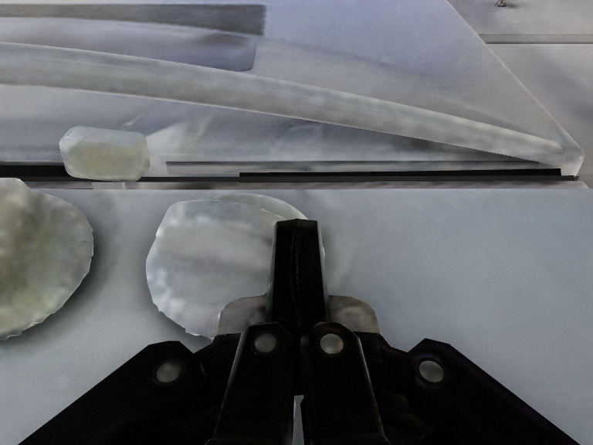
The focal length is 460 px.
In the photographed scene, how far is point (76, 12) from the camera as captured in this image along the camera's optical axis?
15.33 inches

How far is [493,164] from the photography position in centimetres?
22.7

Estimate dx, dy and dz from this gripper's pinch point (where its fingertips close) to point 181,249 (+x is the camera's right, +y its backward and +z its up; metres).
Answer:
(-0.037, -0.009, -0.001)

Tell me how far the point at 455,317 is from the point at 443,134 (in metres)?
0.10

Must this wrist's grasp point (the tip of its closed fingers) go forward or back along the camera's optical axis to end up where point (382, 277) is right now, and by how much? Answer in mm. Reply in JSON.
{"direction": "forward", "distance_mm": 23}

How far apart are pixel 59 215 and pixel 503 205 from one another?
16.3cm

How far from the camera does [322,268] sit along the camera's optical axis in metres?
0.11

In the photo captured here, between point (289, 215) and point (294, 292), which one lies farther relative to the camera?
point (289, 215)

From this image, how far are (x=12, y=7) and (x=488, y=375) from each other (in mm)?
472

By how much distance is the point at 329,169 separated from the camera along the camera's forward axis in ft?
0.74

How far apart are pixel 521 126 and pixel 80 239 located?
0.22 meters

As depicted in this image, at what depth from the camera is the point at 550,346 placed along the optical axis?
143mm

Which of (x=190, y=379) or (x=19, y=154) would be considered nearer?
(x=190, y=379)

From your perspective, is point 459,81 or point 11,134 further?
point 459,81

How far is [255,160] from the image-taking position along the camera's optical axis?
223 millimetres

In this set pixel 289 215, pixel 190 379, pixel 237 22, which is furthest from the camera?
pixel 237 22

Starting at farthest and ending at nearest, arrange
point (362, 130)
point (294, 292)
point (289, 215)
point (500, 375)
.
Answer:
point (362, 130), point (289, 215), point (500, 375), point (294, 292)

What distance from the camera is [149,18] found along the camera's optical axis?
14.97 inches

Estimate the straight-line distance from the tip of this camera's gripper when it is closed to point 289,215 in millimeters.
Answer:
27

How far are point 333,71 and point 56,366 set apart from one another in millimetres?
237

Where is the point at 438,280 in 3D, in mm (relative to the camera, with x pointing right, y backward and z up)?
(48, -158, -20)

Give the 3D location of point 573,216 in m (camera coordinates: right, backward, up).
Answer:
(0.105, -0.176, 0.002)

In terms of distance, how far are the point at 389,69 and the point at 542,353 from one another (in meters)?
0.22

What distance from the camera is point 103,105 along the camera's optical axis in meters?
0.26

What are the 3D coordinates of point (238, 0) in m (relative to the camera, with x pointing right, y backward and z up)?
(-0.053, -0.426, 0.204)

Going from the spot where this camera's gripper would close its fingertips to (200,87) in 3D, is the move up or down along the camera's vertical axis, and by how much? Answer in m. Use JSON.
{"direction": "up", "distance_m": 0.065}

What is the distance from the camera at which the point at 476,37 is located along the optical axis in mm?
351
